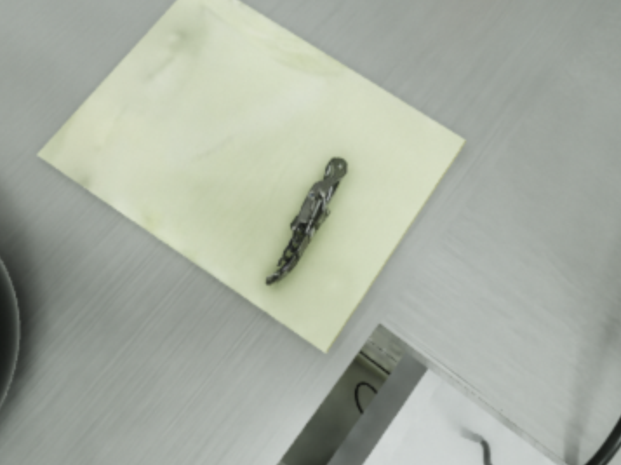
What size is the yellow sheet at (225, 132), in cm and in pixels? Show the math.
Real size ≈ 27.8 cm
Endpoints: (120, 62), (396, 247)
Apparent size = √((396 − 120)² + (247 − 62)²) = 332 px
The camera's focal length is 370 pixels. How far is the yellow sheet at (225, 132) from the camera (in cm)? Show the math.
Distance from the camera = focal length × real size ÷ apparent size = 370 × 27.8 ÷ 332 = 31.0 cm
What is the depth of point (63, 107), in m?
0.308
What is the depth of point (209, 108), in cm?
30.9
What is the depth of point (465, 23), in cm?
33.4
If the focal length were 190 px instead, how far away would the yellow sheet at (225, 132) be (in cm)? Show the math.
Distance from the camera = focal length × real size ÷ apparent size = 190 × 27.8 ÷ 332 = 15.9 cm
